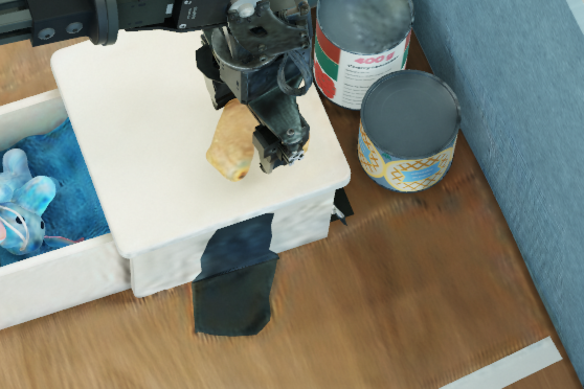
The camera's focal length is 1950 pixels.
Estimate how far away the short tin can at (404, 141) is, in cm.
130.0
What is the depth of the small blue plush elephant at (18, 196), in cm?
129.4
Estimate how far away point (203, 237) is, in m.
1.210
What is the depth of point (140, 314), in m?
1.260
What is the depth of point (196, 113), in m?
1.208
